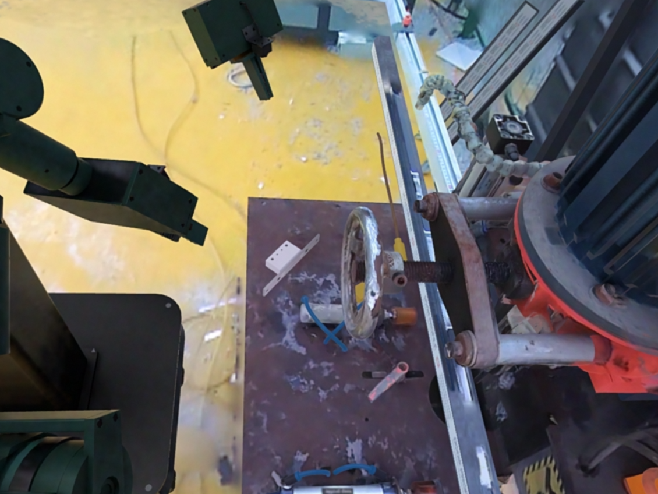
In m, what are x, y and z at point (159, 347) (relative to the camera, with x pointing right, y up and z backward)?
(-0.383, -0.227, -1.127)

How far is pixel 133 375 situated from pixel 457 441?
715 mm

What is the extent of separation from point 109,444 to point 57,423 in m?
0.034

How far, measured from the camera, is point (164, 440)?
101.6 cm

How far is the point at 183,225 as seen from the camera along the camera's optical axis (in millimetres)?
518

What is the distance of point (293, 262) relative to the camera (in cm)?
84.4

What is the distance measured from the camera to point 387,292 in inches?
17.15

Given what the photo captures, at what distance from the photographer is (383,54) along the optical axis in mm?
1185

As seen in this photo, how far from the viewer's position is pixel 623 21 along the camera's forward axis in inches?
57.08

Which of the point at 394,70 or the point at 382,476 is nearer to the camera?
the point at 382,476

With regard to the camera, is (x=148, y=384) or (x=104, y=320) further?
(x=104, y=320)

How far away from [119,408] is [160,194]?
0.728 m

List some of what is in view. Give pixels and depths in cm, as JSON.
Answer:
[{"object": "grey profile bar", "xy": [492, 48], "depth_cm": 194.4}, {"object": "metal handwheel", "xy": [386, 271], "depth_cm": 41.7}]

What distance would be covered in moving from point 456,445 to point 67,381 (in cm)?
71.9

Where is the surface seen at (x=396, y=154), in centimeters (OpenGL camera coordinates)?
(13.7, 18.9, -102.8)

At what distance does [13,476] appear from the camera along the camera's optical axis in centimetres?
29.0

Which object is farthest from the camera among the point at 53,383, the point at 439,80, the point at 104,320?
the point at 104,320

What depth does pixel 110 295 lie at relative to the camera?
118.2 cm
